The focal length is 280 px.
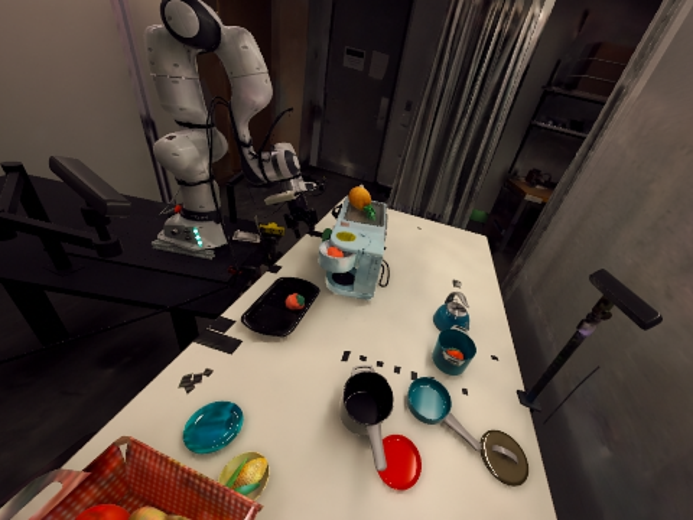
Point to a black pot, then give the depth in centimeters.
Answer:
[367, 410], 65.5 centimeters

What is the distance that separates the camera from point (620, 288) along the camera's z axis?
18.66 inches

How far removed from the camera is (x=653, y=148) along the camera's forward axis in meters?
0.80

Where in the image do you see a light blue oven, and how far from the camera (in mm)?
(354, 237), 924 mm

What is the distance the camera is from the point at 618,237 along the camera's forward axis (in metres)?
0.86

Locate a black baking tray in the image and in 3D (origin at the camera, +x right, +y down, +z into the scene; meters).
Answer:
[270,317], at (-0.204, 0.170, 0.880)

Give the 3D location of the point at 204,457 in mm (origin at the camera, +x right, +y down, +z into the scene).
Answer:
(-253, 373, 578)

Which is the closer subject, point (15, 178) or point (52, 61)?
point (15, 178)

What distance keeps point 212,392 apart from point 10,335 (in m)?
1.64

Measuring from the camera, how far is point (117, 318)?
5.915 ft

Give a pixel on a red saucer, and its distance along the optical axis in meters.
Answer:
(402,467), 0.568 meters

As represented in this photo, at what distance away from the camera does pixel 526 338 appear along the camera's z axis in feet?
4.21

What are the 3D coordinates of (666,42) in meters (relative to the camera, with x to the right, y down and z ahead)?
(1.198, -0.811, 0.838)

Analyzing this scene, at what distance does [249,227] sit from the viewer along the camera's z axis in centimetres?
139.1

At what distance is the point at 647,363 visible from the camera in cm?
63.8

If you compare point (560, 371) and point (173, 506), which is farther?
point (560, 371)

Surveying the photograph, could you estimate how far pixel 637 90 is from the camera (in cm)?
92.8

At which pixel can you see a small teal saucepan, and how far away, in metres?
(428,399), 0.691 metres

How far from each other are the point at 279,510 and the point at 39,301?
5.287 ft

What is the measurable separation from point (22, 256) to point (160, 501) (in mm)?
973

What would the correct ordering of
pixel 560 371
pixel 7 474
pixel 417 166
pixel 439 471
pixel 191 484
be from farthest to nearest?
1. pixel 417 166
2. pixel 7 474
3. pixel 560 371
4. pixel 439 471
5. pixel 191 484

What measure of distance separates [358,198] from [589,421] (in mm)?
1105

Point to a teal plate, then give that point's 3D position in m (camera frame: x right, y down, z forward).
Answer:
(221, 428), at (-0.238, 0.343, 0.617)
